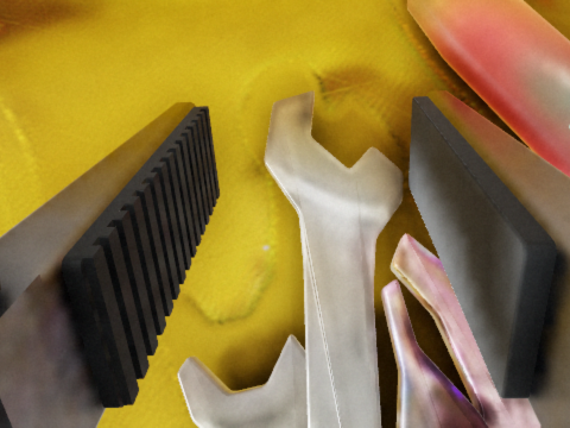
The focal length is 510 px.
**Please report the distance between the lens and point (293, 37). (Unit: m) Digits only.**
0.123

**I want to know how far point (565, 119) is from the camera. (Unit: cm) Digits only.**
10.0

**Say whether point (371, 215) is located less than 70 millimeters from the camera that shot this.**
No

